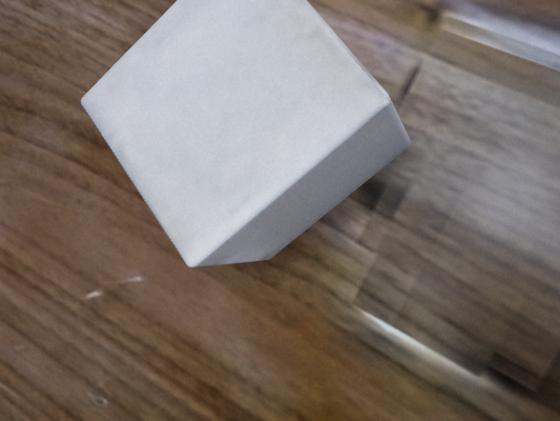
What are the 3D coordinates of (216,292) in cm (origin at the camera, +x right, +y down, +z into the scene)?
(-2.0, 2.6, 16.3)

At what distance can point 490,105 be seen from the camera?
140 millimetres

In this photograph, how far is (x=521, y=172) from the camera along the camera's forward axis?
137 mm

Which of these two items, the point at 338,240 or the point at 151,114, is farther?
the point at 338,240

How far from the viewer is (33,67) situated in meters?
0.19

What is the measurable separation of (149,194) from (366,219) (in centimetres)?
6.4

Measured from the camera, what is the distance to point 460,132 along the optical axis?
5.59 inches

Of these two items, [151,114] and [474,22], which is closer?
[151,114]

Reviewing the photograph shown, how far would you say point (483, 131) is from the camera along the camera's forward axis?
140 millimetres

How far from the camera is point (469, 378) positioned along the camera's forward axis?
0.452 ft

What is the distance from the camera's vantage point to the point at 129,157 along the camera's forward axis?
0.384 ft

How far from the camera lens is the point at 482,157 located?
14.0 centimetres

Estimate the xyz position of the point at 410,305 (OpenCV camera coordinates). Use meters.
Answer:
(0.036, 0.026, 0.144)

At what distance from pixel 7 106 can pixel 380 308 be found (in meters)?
0.16

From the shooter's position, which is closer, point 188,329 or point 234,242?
point 234,242

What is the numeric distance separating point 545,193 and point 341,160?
0.06m

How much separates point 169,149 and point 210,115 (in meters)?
0.01
